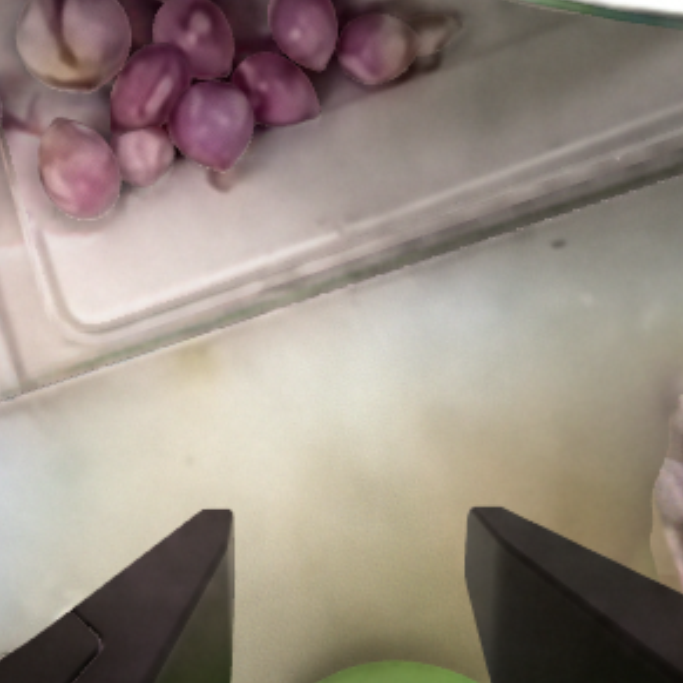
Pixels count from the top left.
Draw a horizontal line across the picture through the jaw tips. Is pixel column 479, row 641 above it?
No.
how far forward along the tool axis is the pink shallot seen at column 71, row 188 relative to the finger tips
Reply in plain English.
Roughly 14.8 centimetres ahead of the tips.
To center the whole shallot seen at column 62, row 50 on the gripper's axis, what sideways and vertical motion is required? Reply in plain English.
Go 7.1 centimetres left and 7.3 centimetres up.
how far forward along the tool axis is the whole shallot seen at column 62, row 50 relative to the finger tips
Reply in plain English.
Roughly 16.1 centimetres ahead of the tips.
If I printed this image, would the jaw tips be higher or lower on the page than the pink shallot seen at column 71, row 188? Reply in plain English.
In the image, the jaw tips appear lower than the pink shallot seen at column 71, row 188.
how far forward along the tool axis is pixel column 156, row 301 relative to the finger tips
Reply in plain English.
Roughly 15.2 centimetres ahead of the tips.
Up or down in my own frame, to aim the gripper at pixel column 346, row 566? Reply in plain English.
Move down.
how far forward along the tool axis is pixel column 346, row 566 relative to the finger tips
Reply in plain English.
Roughly 10.2 centimetres ahead of the tips.
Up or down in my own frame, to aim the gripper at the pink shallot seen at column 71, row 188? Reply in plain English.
Move up.
